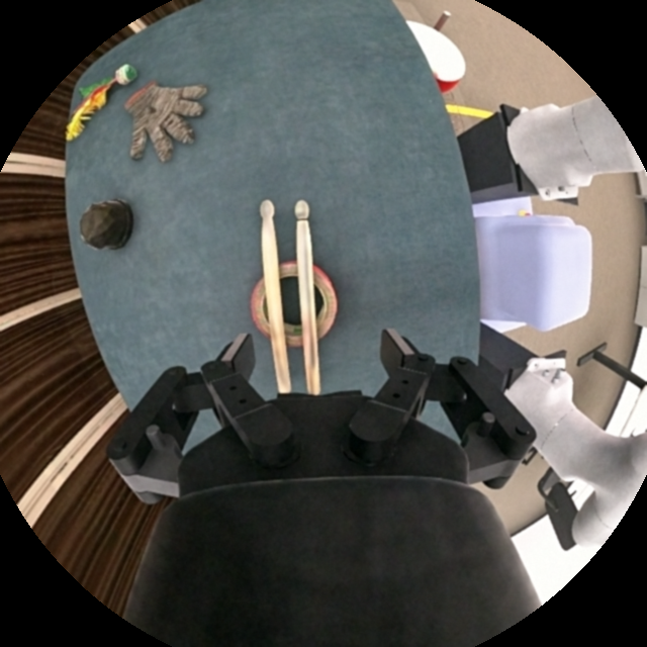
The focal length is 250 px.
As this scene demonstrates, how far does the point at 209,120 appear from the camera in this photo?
0.242 m

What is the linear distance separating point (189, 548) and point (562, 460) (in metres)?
0.496

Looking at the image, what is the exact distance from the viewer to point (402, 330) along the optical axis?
35.1 cm

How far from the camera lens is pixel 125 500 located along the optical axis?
1.399 ft

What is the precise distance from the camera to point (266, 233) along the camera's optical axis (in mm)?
250

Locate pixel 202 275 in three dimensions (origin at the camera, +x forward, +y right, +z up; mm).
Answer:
(316, -172, 68)

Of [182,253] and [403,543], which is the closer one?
[403,543]

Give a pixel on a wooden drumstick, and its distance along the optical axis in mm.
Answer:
(281,357), 296 mm

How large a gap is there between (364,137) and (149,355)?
48.1 centimetres

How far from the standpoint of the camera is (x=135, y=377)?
1.207 ft

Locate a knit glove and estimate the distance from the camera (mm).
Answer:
(153, 102), 204 mm

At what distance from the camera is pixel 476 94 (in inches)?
27.99

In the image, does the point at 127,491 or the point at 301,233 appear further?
the point at 127,491

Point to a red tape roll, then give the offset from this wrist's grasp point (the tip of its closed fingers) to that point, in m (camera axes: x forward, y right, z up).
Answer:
(327, 292), offset (0.136, 0.008, 0.049)

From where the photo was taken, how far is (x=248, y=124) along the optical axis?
25.0 centimetres

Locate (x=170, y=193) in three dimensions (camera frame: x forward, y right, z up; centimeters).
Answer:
(27.5, -22.3, 18.9)

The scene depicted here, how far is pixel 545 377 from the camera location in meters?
0.348

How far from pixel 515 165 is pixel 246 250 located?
463 millimetres

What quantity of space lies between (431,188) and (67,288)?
4.007 ft

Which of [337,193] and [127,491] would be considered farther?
[127,491]
